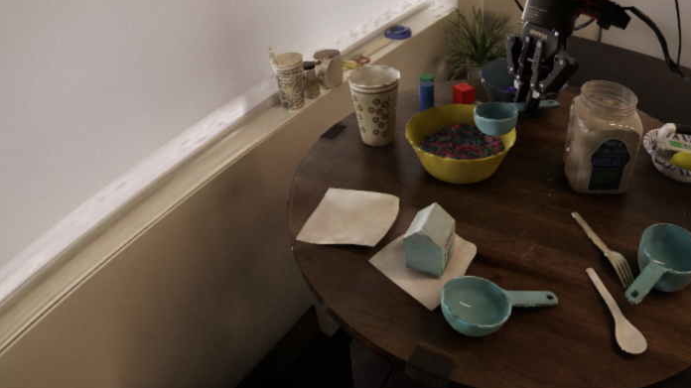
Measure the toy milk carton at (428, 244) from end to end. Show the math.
Physical size ~ 8.5 cm
Endpoints: (417, 269), (444, 210)
Size in the image = sqrt((444 - 417)**2 + (269 - 210)**2) = 65 px
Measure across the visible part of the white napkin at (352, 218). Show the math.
Physical size ~ 12.4 cm
Endpoints: (311, 214), (393, 222)
Size in the image = sqrt((393 - 311)**2 + (222 - 214)**2) = 82 px
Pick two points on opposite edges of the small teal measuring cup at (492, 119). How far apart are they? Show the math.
Physical size ~ 5.8 cm
Endpoints: (474, 119), (517, 119)
Size in the image = 517 - 474 = 43 px
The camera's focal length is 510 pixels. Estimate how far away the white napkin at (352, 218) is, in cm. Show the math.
Distance from the camera = focal length * physical size / size in the image = 510 * 12.4 / 82 = 77.1 cm
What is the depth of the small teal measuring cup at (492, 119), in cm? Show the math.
Distance from the camera = focal length * physical size / size in the image = 510 * 5.8 / 43 = 68.8 cm
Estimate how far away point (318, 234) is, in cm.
72.8
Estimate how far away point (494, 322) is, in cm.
56.5
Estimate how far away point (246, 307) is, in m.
1.501
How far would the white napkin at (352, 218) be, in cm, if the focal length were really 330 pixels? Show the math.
Distance from the camera = focal length * physical size / size in the image = 330 * 12.4 / 82 = 49.9 cm
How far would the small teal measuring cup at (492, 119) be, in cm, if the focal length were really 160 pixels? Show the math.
Distance from the camera = focal length * physical size / size in the image = 160 * 5.8 / 43 = 21.6 cm
